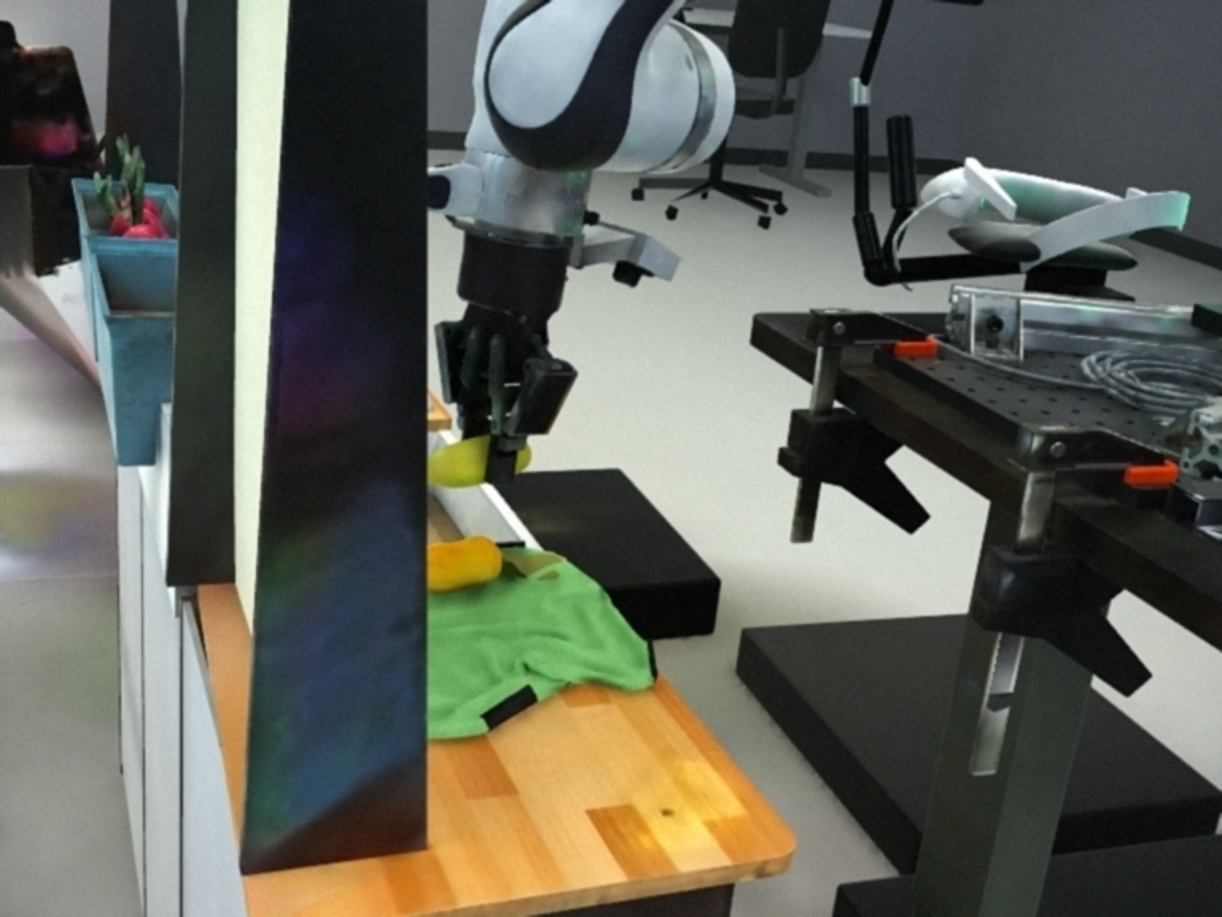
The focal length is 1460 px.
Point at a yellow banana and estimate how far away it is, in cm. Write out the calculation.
Location: (454, 457)
Endpoints: (459, 441), (459, 488)
Size in the image = 488 - 441 = 47 px
Real size ≈ 3.3 cm
Distance = focal length × real size / size in the image = 1460 × 3.3 / 47 = 102.5 cm
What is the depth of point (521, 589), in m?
1.053
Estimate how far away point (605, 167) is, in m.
0.884
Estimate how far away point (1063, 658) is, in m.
1.027
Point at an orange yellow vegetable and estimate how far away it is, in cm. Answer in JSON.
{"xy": [455, 575], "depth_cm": 102.8}
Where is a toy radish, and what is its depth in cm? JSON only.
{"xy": [140, 230], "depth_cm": 131.1}
